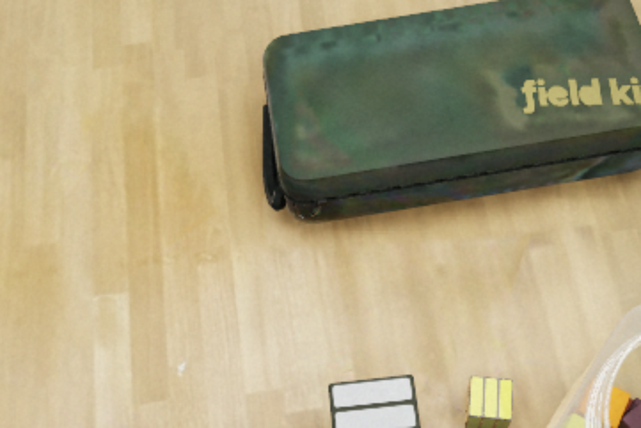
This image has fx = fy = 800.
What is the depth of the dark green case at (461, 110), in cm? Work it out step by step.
Real span ≈ 14.9 cm
Edge pixels: (445, 9), (476, 197)
Span in the image = √((476 − 445)² + (197 − 9)²) = 191 px
Distance from the camera = focal length × real span ÷ span in the image = 800 × 14.9 ÷ 191 = 62.4 cm
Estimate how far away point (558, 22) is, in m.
0.611
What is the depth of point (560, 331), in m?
0.581
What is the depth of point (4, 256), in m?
0.634
